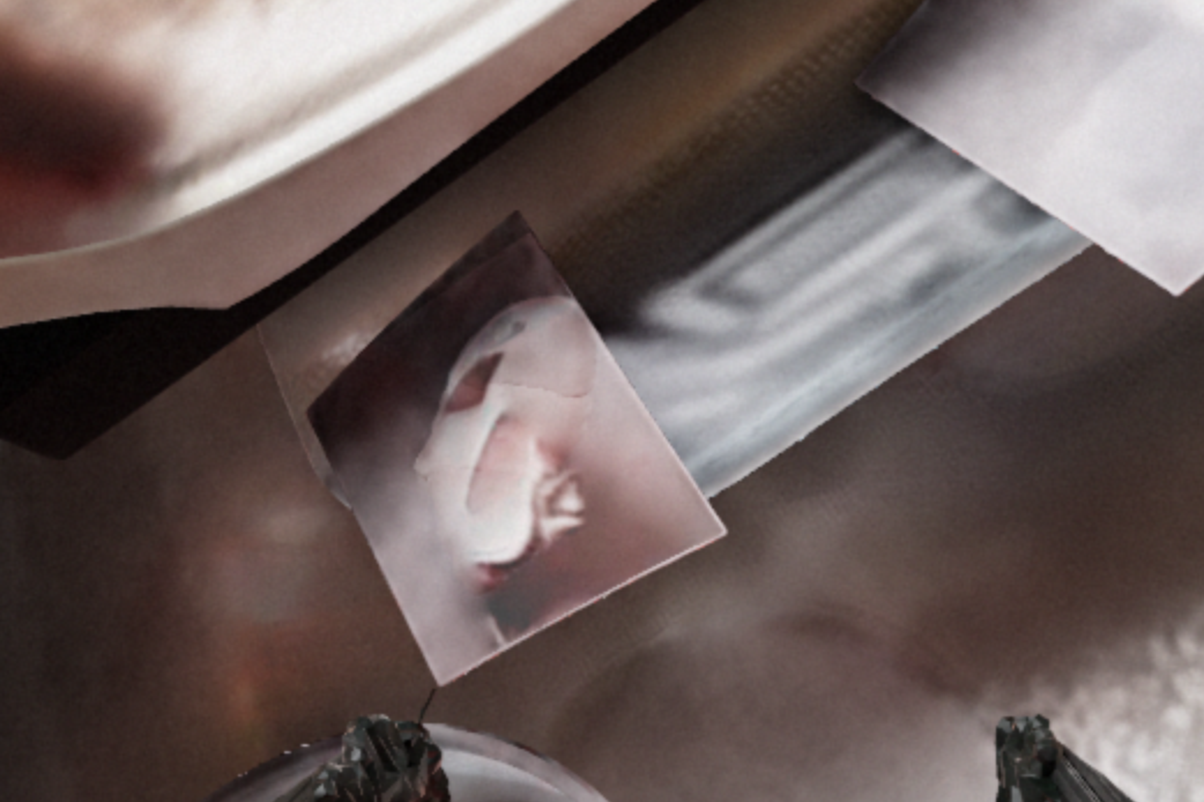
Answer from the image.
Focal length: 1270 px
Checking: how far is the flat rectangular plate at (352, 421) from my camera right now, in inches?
16.7in
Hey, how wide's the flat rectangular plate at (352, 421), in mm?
100mm
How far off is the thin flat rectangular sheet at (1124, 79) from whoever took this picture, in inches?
15.1in
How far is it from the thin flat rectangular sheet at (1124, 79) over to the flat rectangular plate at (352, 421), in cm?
27.1cm
